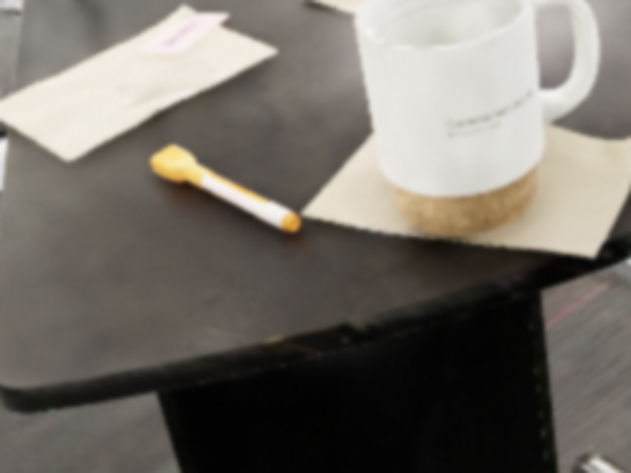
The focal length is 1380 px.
Out of the white mug at (454, 102) and point (484, 395), which one is the farther away? Use a full sentence. Between point (484, 395) and the white mug at (454, 102), the one that lies farther from the camera is point (484, 395).
Where along the depth axis is the orange marker at (268, 209), counting from the camera? Use a full sentence. The estimated depth of the orange marker at (268, 209) from the camera is 744 millimetres.
What's the 3D distance the pink sweetener sachet at (179, 31) to point (484, 395)? Use a full sentence. The segment joining the pink sweetener sachet at (179, 31) and point (484, 395) has a length of 501 millimetres.
Please compare the pink sweetener sachet at (179, 31) and the beige paper at (591, 191) and say which is nearer to the camera. Use a full sentence. Out of the pink sweetener sachet at (179, 31) and the beige paper at (591, 191), closest to the camera is the beige paper.
So how far away from us is point (617, 316) in this picture? Use a full sentence. From where the picture was taken, point (617, 316) is about 2189 millimetres away.
Report the depth value at point (624, 253). Tell me briefly. Along the camera's viewing axis, point (624, 253) is 692 millimetres out.
I'm trying to figure out if point (360, 31) or point (474, 464) is closer to the camera. Which? Use a full sentence. Looking at point (360, 31) and point (474, 464), the camera sits closer to point (360, 31).
